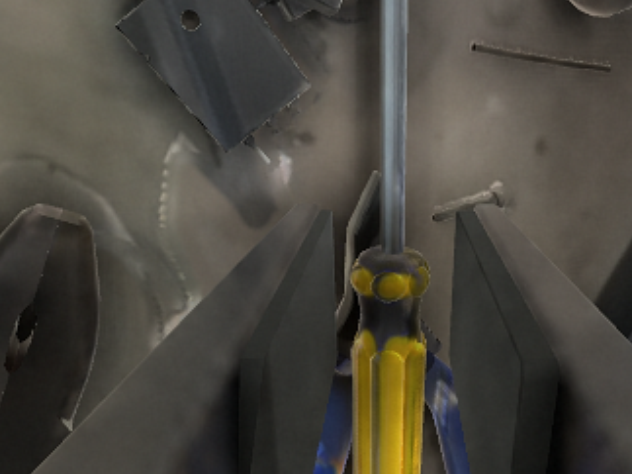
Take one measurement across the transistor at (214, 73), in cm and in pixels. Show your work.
Actual size ≈ 2.0 cm
Edge pixels: (182, 102), (269, 25)
Apparent size = sqrt((269 - 182)^2 + (102 - 25)^2) = 116 px
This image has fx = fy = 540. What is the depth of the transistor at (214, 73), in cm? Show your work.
Distance = focal length * actual size / apparent size = 540 * 2.0 / 116 = 9.3 cm
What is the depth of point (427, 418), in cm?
14.8
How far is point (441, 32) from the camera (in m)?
0.11
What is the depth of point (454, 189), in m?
0.13
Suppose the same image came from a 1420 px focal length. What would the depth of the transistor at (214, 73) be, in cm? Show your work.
Distance = focal length * actual size / apparent size = 1420 * 2.0 / 116 = 24.5 cm
